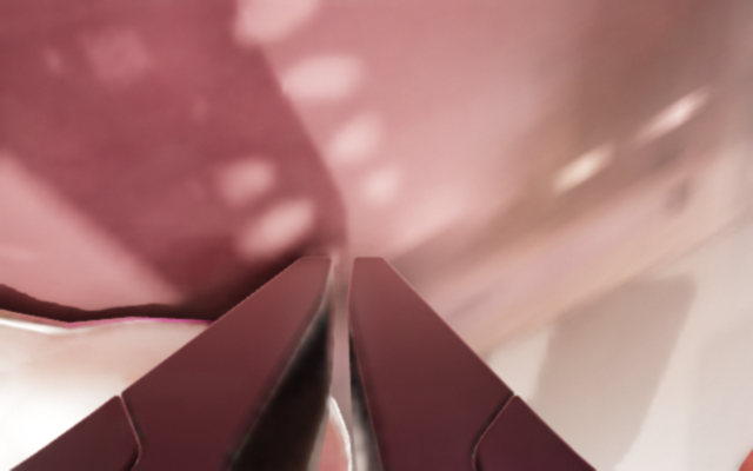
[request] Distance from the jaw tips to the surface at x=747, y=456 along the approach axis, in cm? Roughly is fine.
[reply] 8
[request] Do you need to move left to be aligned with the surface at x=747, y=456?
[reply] No.
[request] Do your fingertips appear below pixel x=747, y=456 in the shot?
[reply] No.
